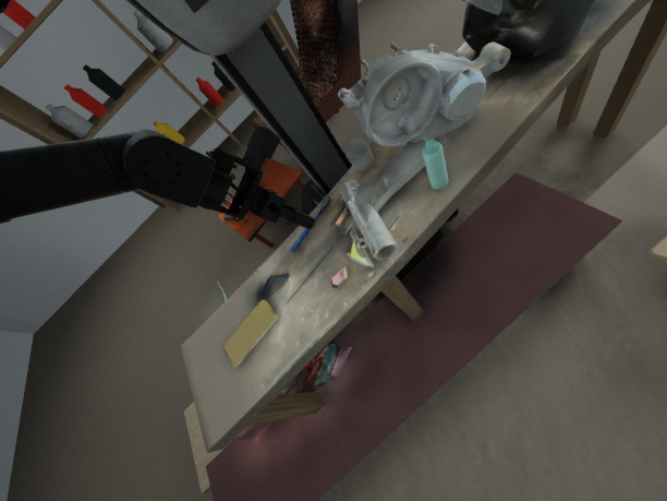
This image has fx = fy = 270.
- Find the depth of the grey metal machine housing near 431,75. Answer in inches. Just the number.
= 18.8
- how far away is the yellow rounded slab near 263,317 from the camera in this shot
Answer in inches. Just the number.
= 24.8
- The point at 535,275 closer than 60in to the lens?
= yes
